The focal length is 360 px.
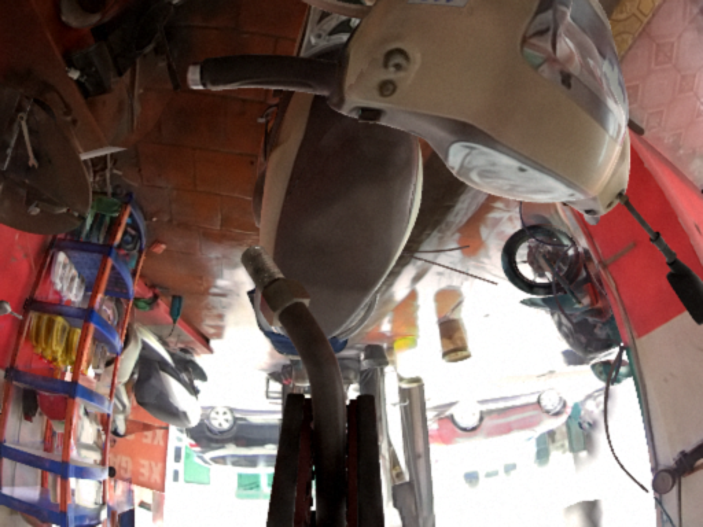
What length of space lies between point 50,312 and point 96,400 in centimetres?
47.2

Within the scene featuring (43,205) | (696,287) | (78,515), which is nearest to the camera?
(696,287)

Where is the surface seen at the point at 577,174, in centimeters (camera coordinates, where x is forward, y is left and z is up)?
(27.6, -20.3, 7.9)

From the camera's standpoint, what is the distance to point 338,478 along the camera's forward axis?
0.089m

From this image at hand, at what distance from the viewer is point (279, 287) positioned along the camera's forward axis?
10.2 cm

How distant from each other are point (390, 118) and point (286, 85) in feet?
0.302

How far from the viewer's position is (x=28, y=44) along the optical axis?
505 mm

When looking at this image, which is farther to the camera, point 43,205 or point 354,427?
point 43,205

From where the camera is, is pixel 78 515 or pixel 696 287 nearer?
pixel 696 287

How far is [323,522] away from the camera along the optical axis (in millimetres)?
87

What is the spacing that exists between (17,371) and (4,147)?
1204 mm

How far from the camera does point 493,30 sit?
231 millimetres

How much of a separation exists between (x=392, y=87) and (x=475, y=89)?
67 millimetres

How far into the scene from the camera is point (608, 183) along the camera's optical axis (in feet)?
1.173

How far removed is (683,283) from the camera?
14.44 inches

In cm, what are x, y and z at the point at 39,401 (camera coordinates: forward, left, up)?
(116.2, 145.9, -64.4)

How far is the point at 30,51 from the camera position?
0.523 metres
